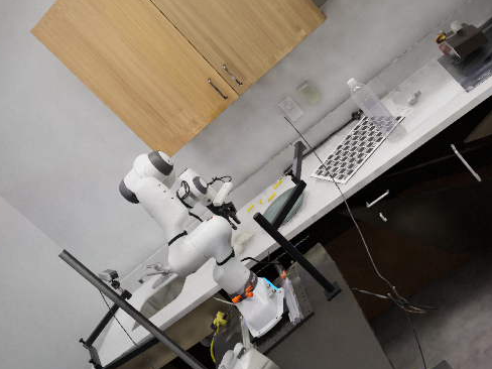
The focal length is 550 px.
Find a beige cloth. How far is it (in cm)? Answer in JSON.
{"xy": [245, 236], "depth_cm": 250.3}
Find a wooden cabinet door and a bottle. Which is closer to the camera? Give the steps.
Wooden cabinet door: at (181, 104), depth ≈ 231.7 cm
Bottle: at (377, 115), depth ≈ 205.5 cm
Comparison: 205.5 < 231.7
Answer: bottle
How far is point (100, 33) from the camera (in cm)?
221.6
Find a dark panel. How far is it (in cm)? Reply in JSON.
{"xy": [487, 62], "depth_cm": 202.3}
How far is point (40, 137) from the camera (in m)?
2.845
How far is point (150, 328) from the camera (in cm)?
179.4
